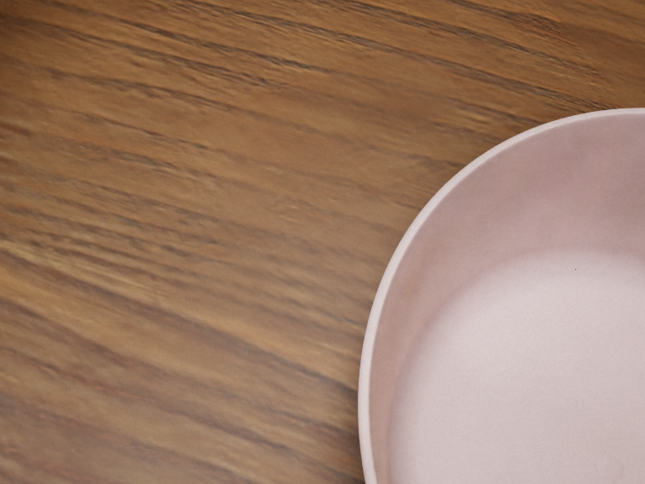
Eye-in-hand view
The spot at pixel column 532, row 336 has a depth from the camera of 18 cm.
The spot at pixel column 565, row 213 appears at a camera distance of 18 cm.
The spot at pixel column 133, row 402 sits 17 cm from the camera.
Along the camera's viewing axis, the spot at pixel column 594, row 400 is 18 cm out.
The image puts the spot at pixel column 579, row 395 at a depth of 18 cm.
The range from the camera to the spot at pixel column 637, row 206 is 18 cm.
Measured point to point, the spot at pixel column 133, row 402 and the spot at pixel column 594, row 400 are 10 cm apart.
